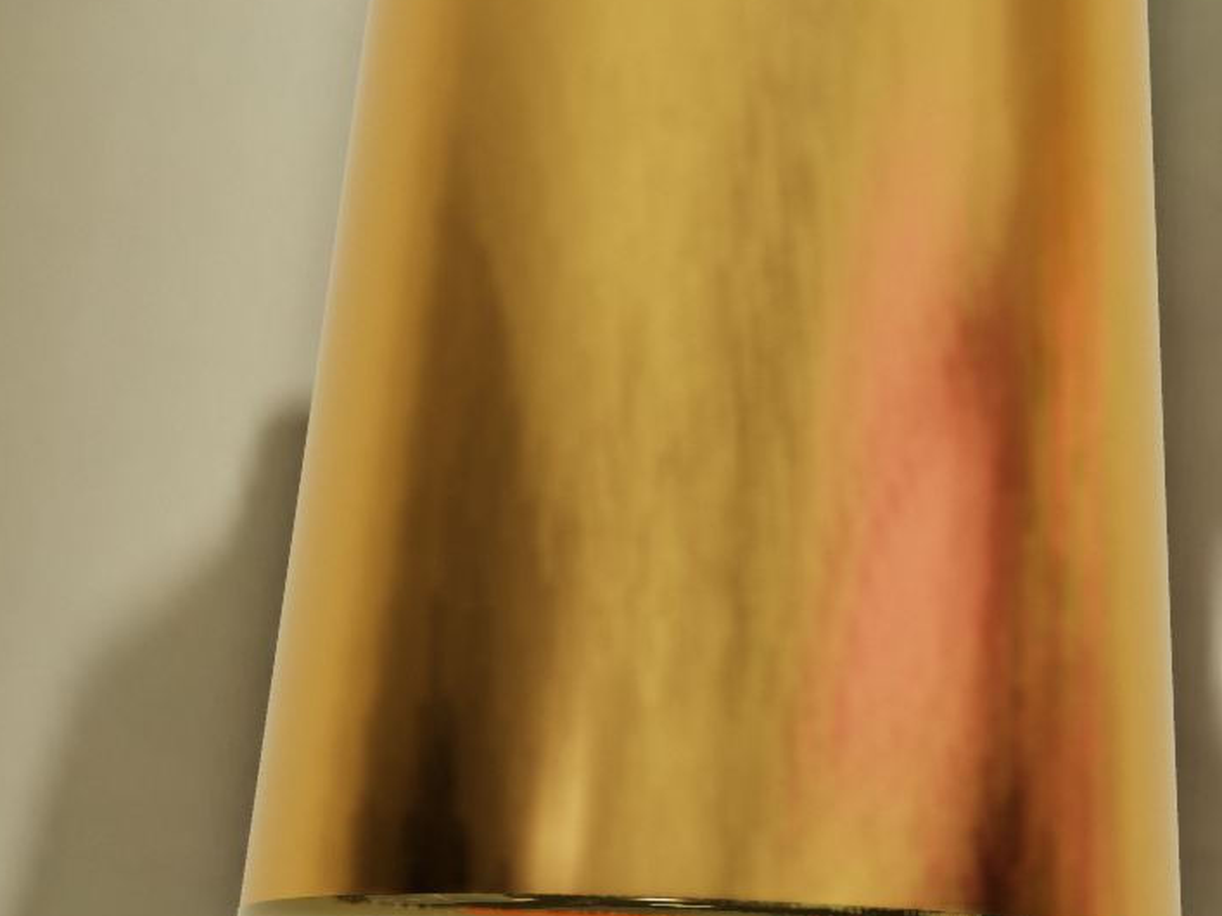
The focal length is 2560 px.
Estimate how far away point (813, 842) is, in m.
0.120
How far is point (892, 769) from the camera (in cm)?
12.2
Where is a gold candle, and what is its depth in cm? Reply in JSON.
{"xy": [699, 146], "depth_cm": 13.0}
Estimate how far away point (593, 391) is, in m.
0.127
